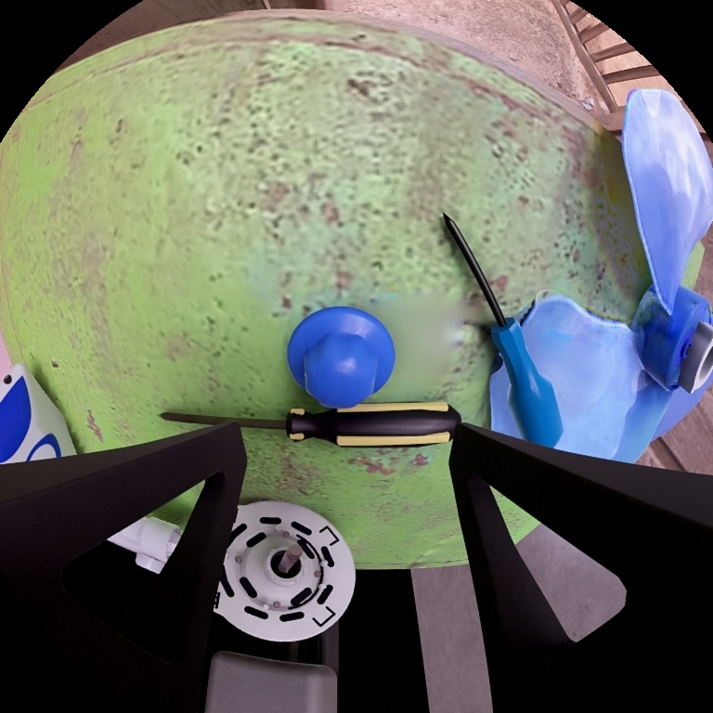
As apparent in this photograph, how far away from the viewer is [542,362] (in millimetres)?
148

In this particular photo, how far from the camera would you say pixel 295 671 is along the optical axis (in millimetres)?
192

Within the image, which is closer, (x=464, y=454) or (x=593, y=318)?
(x=464, y=454)

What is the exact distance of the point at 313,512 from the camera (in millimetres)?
218

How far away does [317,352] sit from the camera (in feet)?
0.417

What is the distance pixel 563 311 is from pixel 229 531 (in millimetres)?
185

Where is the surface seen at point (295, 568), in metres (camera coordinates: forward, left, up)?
(0.166, 0.044, -0.155)

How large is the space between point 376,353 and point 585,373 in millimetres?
146

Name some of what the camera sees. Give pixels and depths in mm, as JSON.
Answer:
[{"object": "blue handled screwdriver", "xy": [535, 420], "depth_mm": 133}, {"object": "blue spinner cap", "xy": [328, 356], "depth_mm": 121}]

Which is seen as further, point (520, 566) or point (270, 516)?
point (270, 516)

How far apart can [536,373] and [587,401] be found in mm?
78

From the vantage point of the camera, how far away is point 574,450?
0.564ft

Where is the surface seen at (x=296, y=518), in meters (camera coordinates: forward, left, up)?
(0.208, 0.050, -0.135)

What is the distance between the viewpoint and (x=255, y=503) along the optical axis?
0.206m

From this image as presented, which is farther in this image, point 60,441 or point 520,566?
point 60,441

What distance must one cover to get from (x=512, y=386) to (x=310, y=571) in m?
0.192

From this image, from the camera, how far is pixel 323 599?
0.539 feet

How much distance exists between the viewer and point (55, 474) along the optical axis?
19 mm
